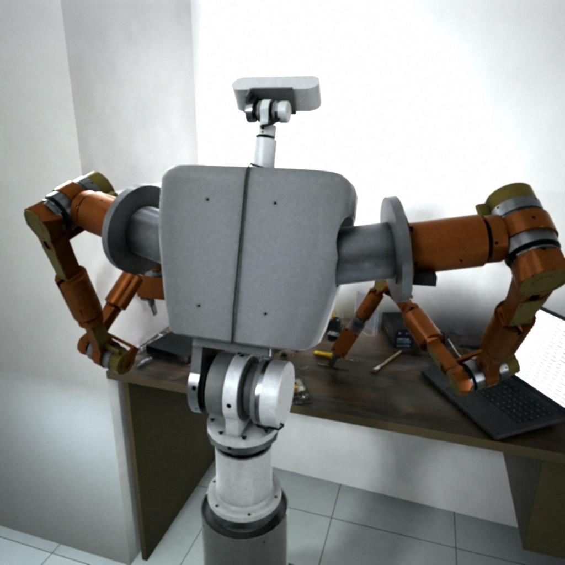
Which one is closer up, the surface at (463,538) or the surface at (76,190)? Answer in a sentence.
The surface at (76,190) is nearer.
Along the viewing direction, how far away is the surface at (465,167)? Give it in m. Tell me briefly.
Estimated at 1.46 m.
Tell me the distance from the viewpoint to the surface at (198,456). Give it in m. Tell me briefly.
1.94 m or so.
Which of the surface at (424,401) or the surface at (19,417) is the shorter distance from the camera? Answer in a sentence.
The surface at (424,401) is closer to the camera.
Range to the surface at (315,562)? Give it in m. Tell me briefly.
Looks like 1.62 m.
